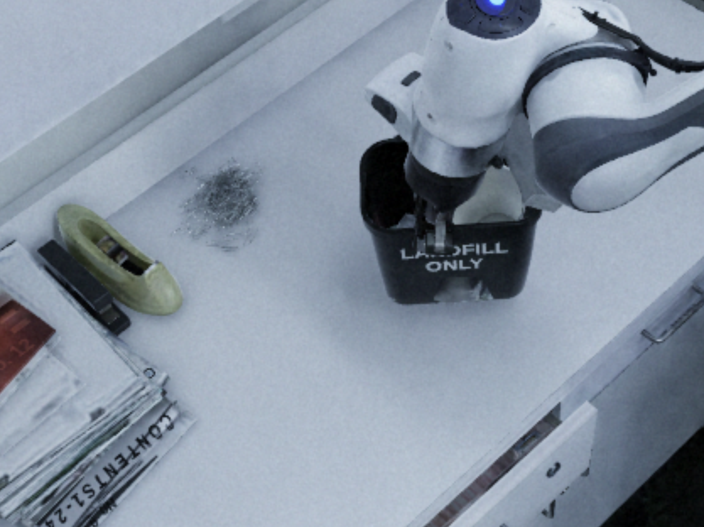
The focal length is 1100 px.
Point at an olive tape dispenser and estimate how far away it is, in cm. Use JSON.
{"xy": [152, 287], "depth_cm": 131.7}
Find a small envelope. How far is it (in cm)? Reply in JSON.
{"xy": [59, 385], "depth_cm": 120.1}
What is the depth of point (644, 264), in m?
1.33
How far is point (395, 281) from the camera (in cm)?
121.5
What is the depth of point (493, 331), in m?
1.30
